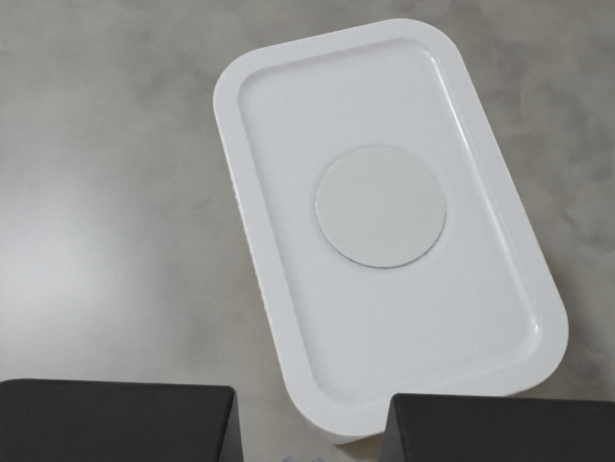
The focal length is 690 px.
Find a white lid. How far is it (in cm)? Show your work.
Position in the image: (414, 177)
Opposite edges: (252, 259), (515, 187)
Span in the image = √((515 − 252)² + (259 − 187)²) = 273 px
True span ≈ 10.5 cm
Distance from the camera = focal length × true span ÷ span in the image = 690 × 10.5 ÷ 273 = 26.5 cm
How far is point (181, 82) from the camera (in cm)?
46.4
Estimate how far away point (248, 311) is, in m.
0.411
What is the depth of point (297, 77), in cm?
28.2
